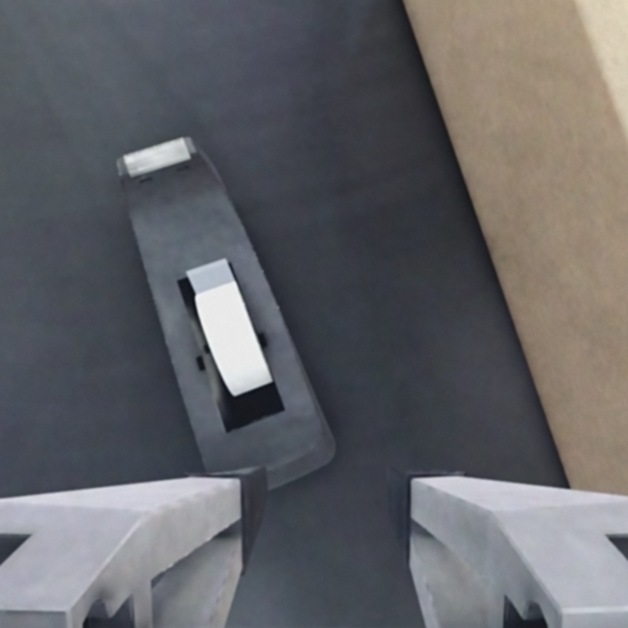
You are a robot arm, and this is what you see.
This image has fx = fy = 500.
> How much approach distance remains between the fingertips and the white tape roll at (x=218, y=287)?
Roughly 3.9 inches.
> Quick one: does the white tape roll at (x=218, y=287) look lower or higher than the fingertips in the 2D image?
In the 2D image, the white tape roll at (x=218, y=287) appears higher than the fingertips.
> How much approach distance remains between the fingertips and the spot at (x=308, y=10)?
Roughly 7.7 inches.
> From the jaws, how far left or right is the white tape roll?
2.1 inches left, roughly.
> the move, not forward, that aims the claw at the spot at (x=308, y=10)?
Move 0.6 inches left and 8.2 inches up to align with the spot at (x=308, y=10).
